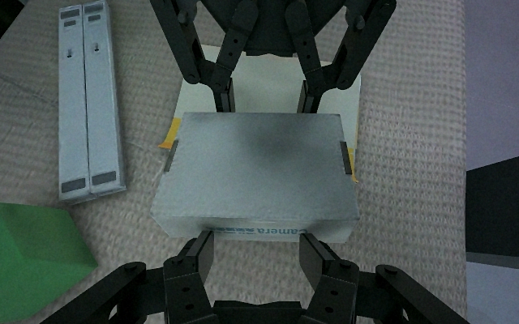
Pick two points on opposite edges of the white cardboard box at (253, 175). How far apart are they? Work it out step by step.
Physical span ≈ 12.8 cm
Edges: (163, 173), (352, 178)
Span in the image = √((352 − 163)² + (178 − 173)²) = 189 px
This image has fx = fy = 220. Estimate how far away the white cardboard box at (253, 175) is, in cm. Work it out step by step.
Depth = focal length × physical span ÷ span in the image = 220 × 12.8 ÷ 189 = 14.9 cm
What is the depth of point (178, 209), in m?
0.139
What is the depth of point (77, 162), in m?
0.231
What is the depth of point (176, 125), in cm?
25.4
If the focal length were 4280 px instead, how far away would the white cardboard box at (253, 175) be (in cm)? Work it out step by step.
Depth = focal length × physical span ÷ span in the image = 4280 × 12.8 ÷ 189 = 289.9 cm
